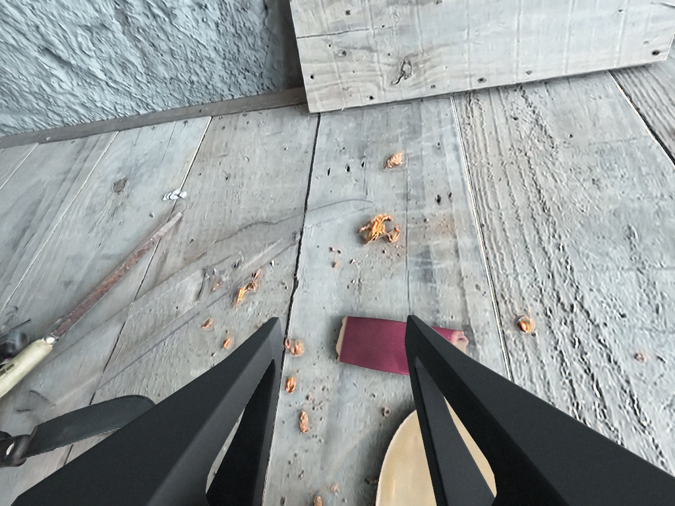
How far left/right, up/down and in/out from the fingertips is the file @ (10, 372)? Left: 0.354 m; down: 0.191 m; forward: 0.143 m
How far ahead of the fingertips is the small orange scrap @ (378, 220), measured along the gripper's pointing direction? Approx. 0.239 m
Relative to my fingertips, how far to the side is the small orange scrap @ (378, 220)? Right: 0.046 m
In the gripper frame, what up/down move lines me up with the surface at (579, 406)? Down: 0.134 m
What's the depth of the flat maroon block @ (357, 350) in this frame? Approx. 0.277 m
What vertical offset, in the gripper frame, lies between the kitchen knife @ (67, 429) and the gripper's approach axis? Down: 0.117 m
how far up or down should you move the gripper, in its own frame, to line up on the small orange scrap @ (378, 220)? Down: 0.056 m
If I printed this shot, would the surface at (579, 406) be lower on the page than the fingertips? Yes
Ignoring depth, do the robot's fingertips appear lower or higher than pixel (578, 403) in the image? Higher
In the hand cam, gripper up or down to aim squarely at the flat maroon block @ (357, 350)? Down
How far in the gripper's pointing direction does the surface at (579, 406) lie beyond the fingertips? Approx. 0.061 m
